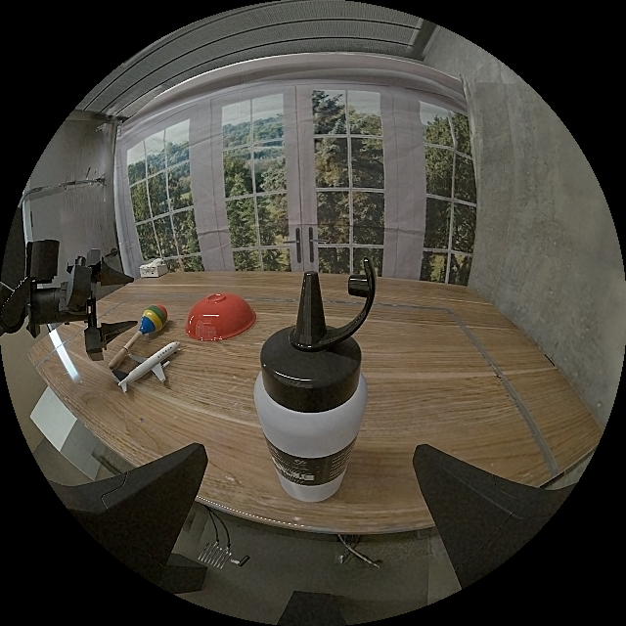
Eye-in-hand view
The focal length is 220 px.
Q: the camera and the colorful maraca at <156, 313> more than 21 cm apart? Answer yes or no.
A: yes
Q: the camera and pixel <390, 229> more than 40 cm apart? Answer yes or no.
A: yes
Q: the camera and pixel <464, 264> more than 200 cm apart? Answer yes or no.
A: no
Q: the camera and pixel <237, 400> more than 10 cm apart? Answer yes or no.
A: yes
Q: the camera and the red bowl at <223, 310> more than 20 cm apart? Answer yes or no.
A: yes
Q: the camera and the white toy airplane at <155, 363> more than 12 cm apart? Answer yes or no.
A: yes
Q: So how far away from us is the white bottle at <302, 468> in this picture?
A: 10.1 cm
